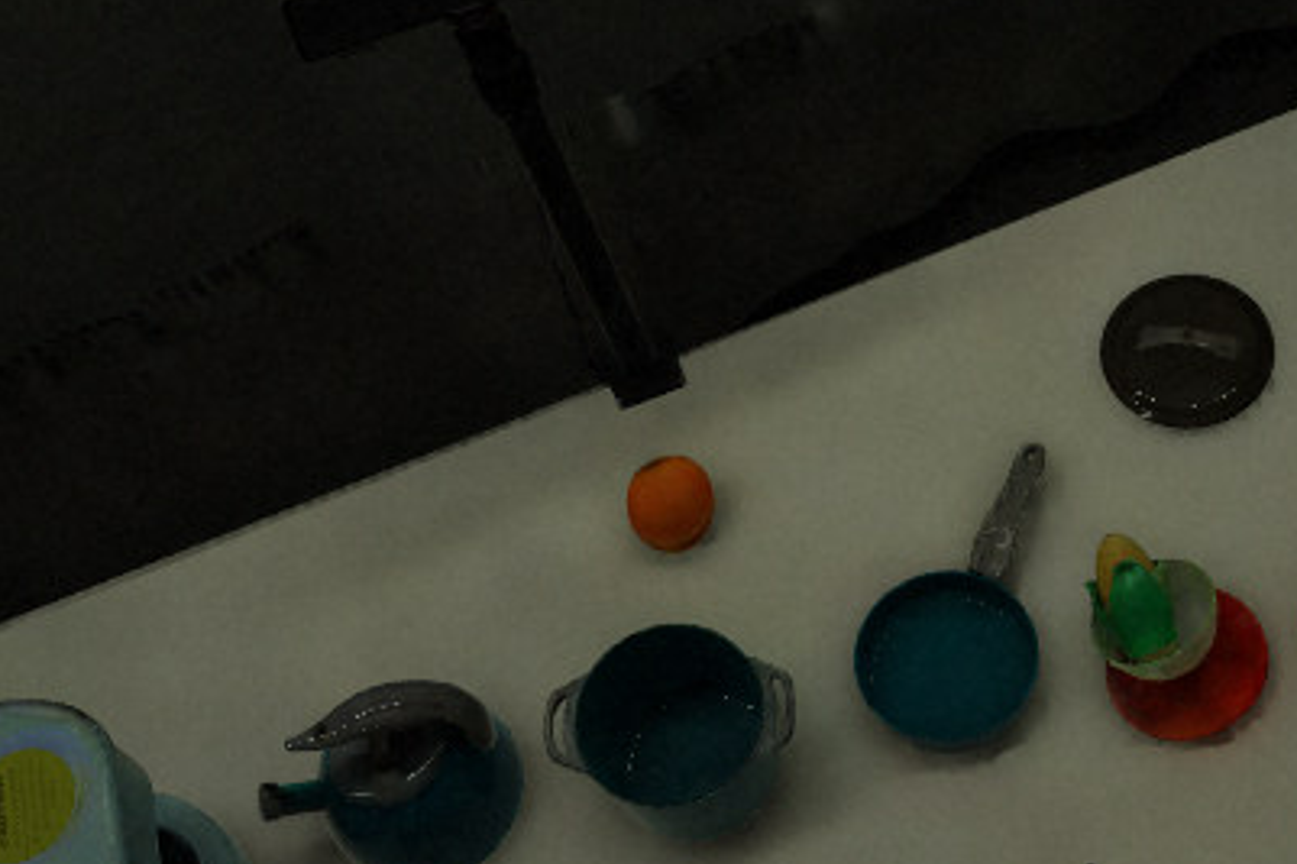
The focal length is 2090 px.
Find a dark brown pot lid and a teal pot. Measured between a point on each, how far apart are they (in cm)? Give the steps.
Dark brown pot lid: at (1156, 338), depth ≈ 135.3 cm
Teal pot: at (671, 758), depth ≈ 129.3 cm
Difference across the image ≈ 40.7 cm
Depth difference = 135.3 - 129.3 = 6.0 cm
Total distance = √(difference across the image² + depth difference²) = √(40.7² + 6.0²) = 41.1 cm
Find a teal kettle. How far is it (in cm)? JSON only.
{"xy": [447, 842], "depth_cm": 125.0}
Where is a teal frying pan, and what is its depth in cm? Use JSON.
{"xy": [949, 694], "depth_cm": 128.8}
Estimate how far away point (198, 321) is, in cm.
184.9
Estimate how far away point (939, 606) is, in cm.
131.2
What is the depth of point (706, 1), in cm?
185.2
